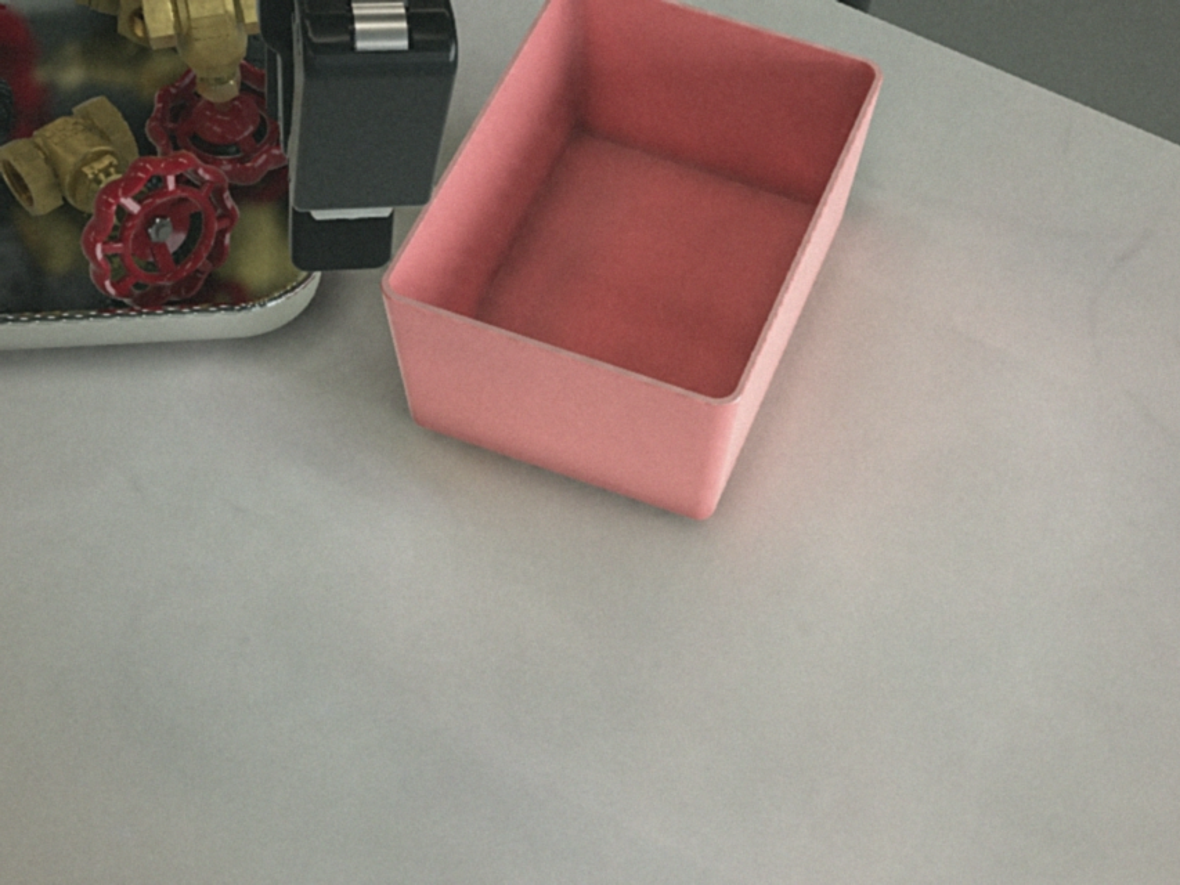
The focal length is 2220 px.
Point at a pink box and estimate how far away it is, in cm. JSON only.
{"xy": [559, 215], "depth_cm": 70.8}
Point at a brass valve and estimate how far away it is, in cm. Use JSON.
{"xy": [57, 168], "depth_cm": 67.6}
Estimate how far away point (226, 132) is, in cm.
70.3
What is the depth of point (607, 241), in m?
0.703
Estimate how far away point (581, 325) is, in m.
0.683
